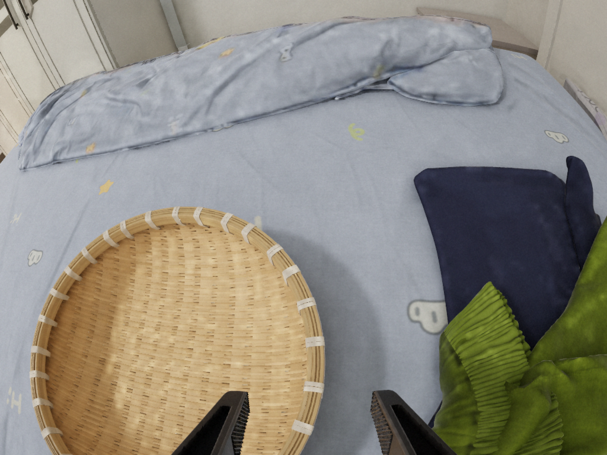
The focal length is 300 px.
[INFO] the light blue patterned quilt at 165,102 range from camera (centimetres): 50.5
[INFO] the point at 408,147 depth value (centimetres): 38.8
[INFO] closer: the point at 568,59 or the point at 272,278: point at 272,278
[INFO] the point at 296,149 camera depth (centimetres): 41.4
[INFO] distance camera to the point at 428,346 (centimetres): 23.3
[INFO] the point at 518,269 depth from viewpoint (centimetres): 24.6
